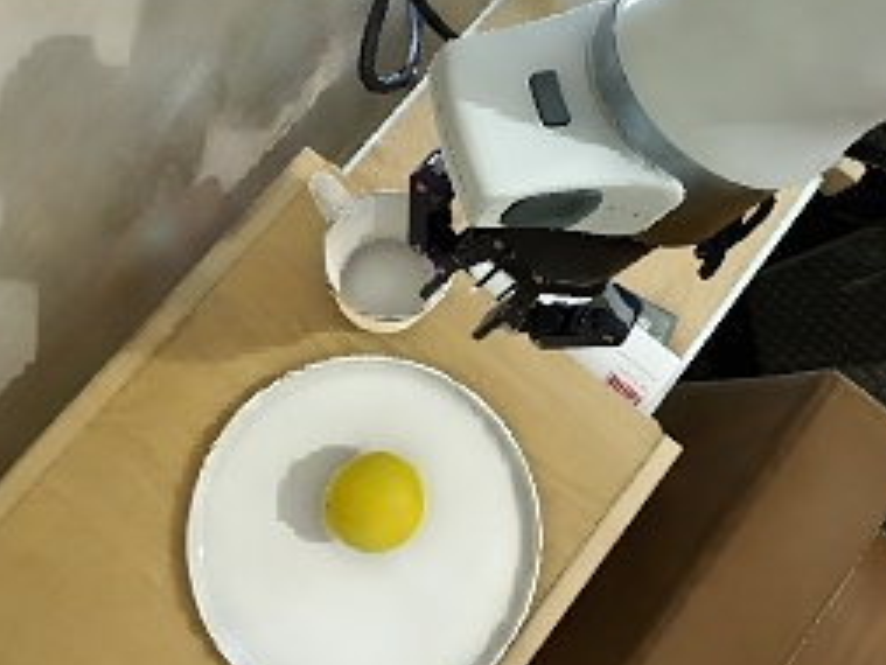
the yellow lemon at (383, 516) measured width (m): 0.07
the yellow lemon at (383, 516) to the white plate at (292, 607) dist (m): 0.12
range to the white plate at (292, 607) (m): 0.51
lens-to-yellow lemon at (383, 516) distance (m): 0.46
